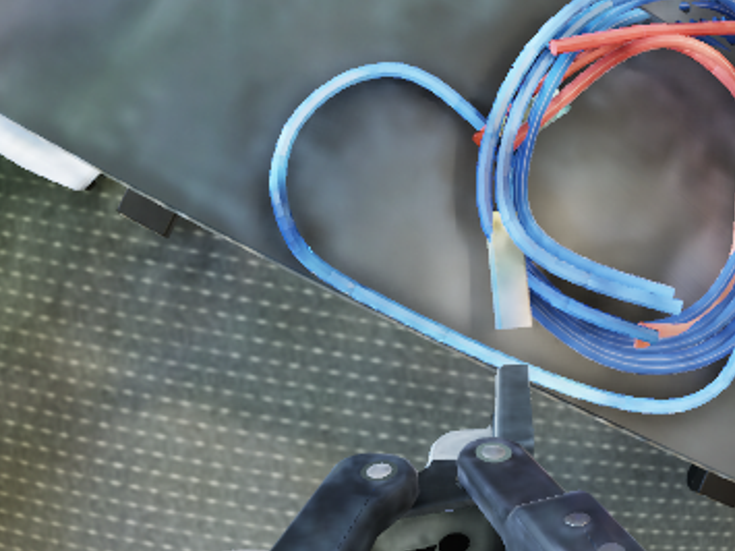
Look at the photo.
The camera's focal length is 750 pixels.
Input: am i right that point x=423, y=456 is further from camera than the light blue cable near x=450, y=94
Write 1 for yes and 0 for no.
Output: 1
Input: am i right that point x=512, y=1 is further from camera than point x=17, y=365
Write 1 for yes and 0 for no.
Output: 0
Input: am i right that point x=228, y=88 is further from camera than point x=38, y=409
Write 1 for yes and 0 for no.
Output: 0
